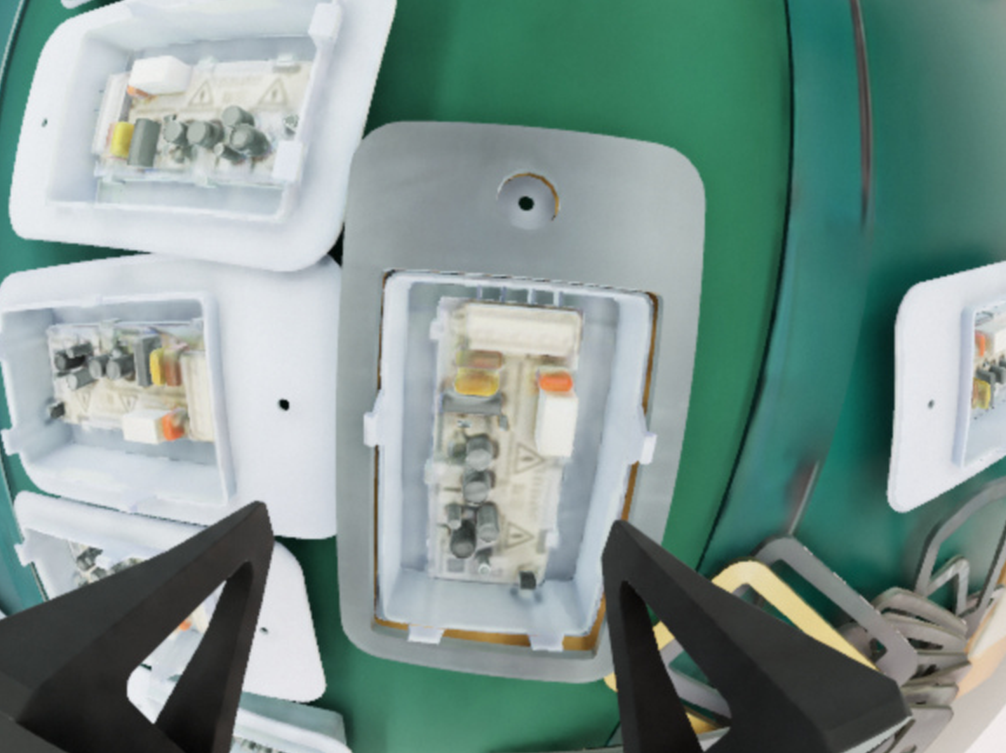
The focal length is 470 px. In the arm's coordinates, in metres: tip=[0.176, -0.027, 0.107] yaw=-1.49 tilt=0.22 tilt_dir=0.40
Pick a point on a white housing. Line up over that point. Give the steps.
White housing: at (963, 333)
Spot straight below the gripper: (453, 452)
Offset right in the picture ~ 0.211 m
Offset up in the picture ~ 0.067 m
Picture right, in the arm's axes = (cos(yaw), sin(yaw)) = (cos(-1.49), sin(-1.49)) = (0.081, -0.997)
Picture up, in the arm's axes = (-sin(yaw), cos(yaw)) = (0.997, 0.081)
Move = offset right * picture right + offset up * picture up = 0.211 * (0.081, -0.997) + 0.067 * (0.997, 0.081) = (0.084, -0.205) m
Goal = tip + move = (0.176, -0.027) + (0.084, -0.205) = (0.260, -0.232) m
Length of the move = sqrt(0.084**2 + (-0.205)**2) = 0.222 m
Lined up before moving (within 0.02 m)? 0.222 >= 0.02, so no
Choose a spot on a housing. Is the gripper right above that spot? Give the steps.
Housing: at (237, 127)
Spot straight below the gripper: (453, 452)
Offset right in the picture ~ -0.074 m
Offset up in the picture ~ 0.105 m
Picture right, in the arm's axes = (cos(yaw), sin(yaw)) = (cos(-1.49), sin(-1.49)) = (0.081, -0.997)
Picture up, in the arm's axes = (-sin(yaw), cos(yaw)) = (0.997, 0.081)
Move = offset right * picture right + offset up * picture up = -0.074 * (0.081, -0.997) + 0.105 * (0.997, 0.081) = (0.099, 0.082) m
Goal = tip + move = (0.176, -0.027) + (0.099, 0.082) = (0.275, 0.055) m
Length of the move = sqrt(0.099**2 + 0.082**2) = 0.129 m
Lined up (within 0.02 m)? 0.129 >= 0.02, so no
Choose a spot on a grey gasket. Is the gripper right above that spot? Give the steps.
Grey gasket: at (643, 235)
Spot straight below the gripper: (453, 452)
Offset right in the picture ~ 0.047 m
Offset up in the picture ~ 0.073 m
Picture right, in the arm's axes = (cos(yaw), sin(yaw)) = (cos(-1.49), sin(-1.49)) = (0.081, -0.997)
Picture up, in the arm's axes = (-sin(yaw), cos(yaw)) = (0.997, 0.081)
Move = offset right * picture right + offset up * picture up = 0.047 * (0.081, -0.997) + 0.073 * (0.997, 0.081) = (0.077, -0.041) m
Goal = tip + move = (0.176, -0.027) + (0.077, -0.041) = (0.253, -0.068) m
Length of the move = sqrt(0.077**2 + (-0.041)**2) = 0.087 m
Lined up (within 0.02 m)? 0.087 >= 0.02, so no
